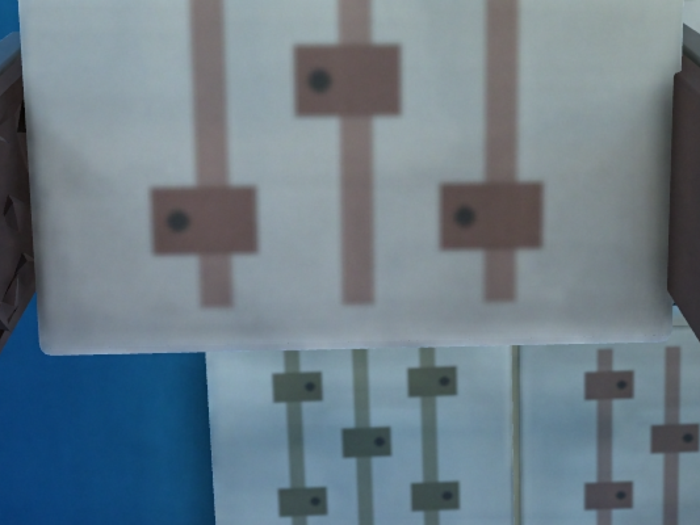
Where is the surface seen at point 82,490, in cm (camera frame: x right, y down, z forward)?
(-6.8, 5.8, 21.3)

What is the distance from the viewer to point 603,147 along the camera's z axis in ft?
0.262

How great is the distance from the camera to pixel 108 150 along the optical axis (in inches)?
3.07

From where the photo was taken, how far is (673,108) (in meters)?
0.079

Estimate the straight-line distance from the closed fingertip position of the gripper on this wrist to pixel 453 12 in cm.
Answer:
2.3

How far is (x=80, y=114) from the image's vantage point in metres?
0.078

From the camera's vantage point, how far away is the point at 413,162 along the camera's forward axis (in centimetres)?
7.9

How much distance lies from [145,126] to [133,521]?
16.2 centimetres

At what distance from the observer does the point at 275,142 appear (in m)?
0.079

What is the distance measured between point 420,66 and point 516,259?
0.067ft

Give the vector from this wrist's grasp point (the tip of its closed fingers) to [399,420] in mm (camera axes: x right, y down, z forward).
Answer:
(11, 52, 89)

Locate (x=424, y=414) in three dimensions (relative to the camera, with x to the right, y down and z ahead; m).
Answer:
(0.017, 0.034, 0.185)

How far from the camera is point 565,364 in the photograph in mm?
185

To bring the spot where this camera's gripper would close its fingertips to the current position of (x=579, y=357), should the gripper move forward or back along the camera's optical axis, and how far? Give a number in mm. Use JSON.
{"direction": "forward", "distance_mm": 87}

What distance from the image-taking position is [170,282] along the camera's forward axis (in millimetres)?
80

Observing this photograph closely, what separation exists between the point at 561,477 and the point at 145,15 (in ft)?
0.484

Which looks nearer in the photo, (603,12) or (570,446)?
(603,12)

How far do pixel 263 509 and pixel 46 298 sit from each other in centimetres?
12.0

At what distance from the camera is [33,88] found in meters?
0.077

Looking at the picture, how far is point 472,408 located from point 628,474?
0.127 feet

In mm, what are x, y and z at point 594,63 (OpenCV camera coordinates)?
(23, -19, 79)

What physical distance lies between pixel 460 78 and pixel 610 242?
2.1 cm

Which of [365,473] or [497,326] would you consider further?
[365,473]

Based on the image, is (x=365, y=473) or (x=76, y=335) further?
(x=365, y=473)

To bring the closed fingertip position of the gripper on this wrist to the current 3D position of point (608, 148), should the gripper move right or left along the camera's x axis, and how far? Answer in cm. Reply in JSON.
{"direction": "right", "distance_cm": 2.5}
